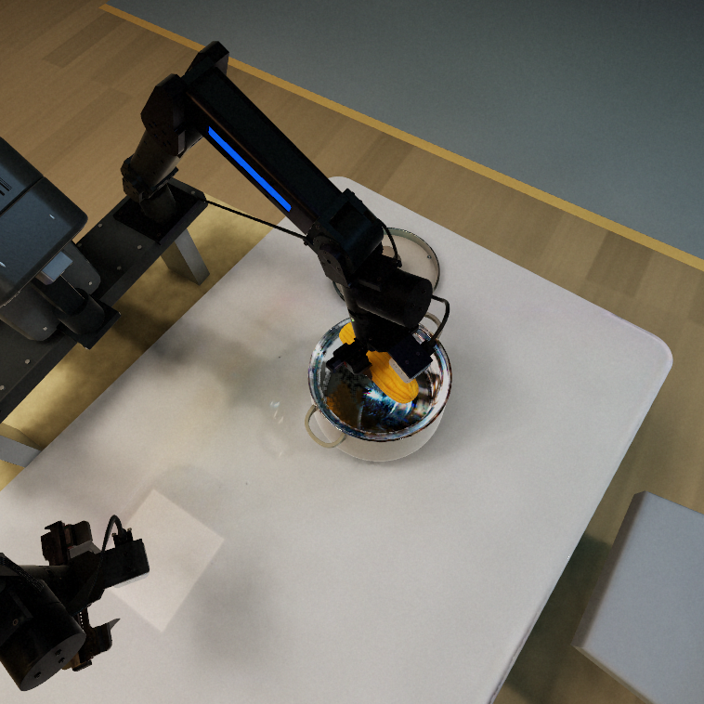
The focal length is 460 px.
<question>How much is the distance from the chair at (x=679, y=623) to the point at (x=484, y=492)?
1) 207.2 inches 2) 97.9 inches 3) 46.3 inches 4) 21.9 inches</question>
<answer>4</answer>
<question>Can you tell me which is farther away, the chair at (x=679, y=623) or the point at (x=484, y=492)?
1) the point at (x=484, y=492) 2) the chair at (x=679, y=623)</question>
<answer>2</answer>
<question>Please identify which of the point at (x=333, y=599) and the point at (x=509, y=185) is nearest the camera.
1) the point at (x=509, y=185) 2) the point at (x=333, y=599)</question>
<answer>2</answer>
